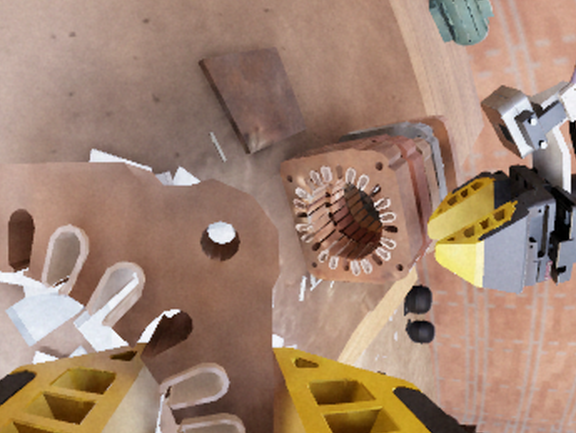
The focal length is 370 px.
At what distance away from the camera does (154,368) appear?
2.49 inches

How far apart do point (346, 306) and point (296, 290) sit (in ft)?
0.33

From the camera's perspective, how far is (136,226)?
0.201ft

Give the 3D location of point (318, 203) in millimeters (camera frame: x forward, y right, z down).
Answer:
(344, 28, -12)

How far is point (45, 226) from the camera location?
2.30 inches

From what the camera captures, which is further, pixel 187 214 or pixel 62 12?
pixel 62 12

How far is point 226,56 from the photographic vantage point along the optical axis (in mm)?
278

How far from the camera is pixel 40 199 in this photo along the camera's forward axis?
5.8 centimetres

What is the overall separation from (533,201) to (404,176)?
0.345 feet

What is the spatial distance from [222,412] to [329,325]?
0.34 meters

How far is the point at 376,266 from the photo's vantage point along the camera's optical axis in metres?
0.31

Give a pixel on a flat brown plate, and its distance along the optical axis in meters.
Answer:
[249,101], 0.297 meters

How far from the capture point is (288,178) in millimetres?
333

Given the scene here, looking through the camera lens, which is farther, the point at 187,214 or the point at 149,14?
the point at 149,14

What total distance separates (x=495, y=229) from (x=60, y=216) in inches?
9.13

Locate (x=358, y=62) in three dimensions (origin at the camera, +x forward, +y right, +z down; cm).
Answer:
(47.3, 10.1, -20.7)

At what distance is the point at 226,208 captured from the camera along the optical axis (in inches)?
2.51

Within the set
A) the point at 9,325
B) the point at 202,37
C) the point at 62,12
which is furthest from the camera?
the point at 202,37
